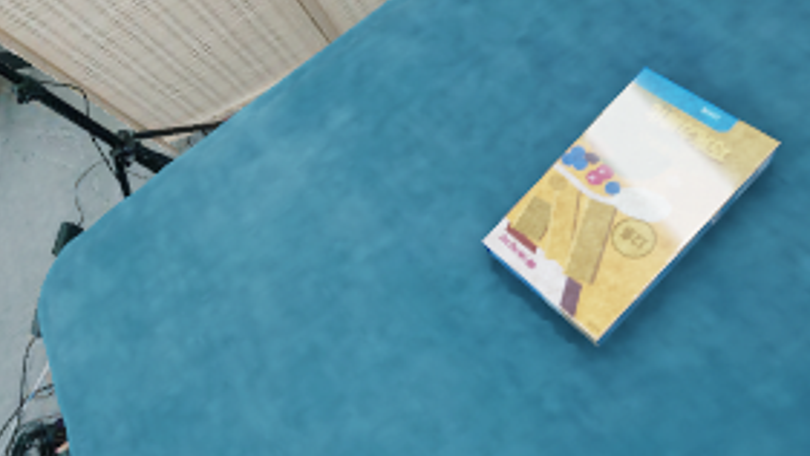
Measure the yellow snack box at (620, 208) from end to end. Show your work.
True size ≈ 15.2 cm
Opposite edges: (539, 295), (715, 107)
Apparent size = √((715 − 539)² + (295 − 107)²) = 258 px
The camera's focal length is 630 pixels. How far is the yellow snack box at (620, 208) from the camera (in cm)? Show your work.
Depth = focal length × true size / apparent size = 630 × 15.2 / 258 = 37.1 cm
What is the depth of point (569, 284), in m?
0.37
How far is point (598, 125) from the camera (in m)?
0.40
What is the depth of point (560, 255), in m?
0.38
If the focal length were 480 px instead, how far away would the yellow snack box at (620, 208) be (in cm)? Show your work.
Depth = focal length × true size / apparent size = 480 × 15.2 / 258 = 28.3 cm
